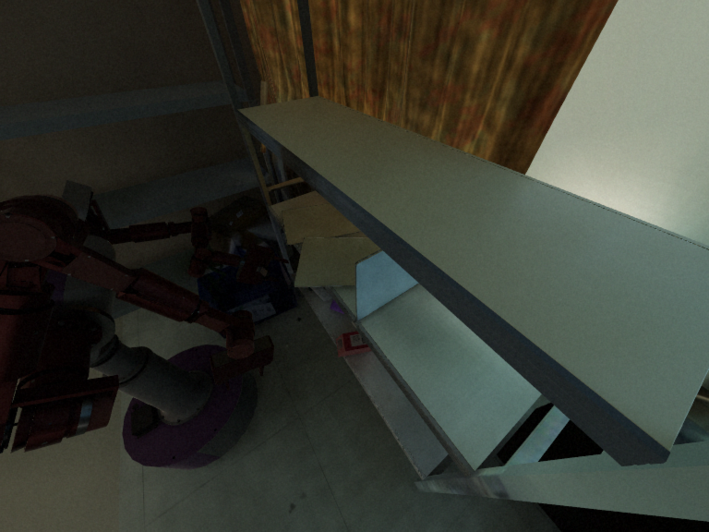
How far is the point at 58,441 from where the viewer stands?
1.423 ft

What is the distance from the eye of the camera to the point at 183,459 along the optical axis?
3.421ft

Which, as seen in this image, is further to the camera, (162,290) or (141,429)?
(141,429)

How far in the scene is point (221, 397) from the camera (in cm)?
121.0

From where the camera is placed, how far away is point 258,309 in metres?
1.695

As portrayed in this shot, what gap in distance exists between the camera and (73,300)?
0.557 m

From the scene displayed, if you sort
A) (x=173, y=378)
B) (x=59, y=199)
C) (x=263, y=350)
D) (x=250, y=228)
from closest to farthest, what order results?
(x=59, y=199)
(x=263, y=350)
(x=173, y=378)
(x=250, y=228)

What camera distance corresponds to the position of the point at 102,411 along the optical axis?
474 millimetres

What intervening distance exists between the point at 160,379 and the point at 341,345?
2.695 feet

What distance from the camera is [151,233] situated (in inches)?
39.06

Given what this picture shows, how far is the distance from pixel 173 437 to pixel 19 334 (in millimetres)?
1072

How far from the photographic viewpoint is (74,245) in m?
0.333

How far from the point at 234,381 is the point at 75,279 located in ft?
2.961

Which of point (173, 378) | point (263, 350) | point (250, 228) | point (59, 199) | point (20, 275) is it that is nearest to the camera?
point (20, 275)

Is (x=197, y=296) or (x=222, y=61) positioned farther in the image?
(x=222, y=61)

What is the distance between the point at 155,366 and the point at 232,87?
1.172m

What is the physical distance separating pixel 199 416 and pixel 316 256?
0.987 meters

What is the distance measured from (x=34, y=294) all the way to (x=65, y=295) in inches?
10.30

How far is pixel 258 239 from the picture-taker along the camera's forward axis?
175.2cm

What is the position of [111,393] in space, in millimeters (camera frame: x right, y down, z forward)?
(-512, 269, 494)

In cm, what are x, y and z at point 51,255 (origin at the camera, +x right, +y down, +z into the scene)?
(-41.6, -1.5, 32.2)

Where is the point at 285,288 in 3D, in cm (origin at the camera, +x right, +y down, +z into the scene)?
(-49.5, 16.3, 168.9)

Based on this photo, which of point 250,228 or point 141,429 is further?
point 250,228
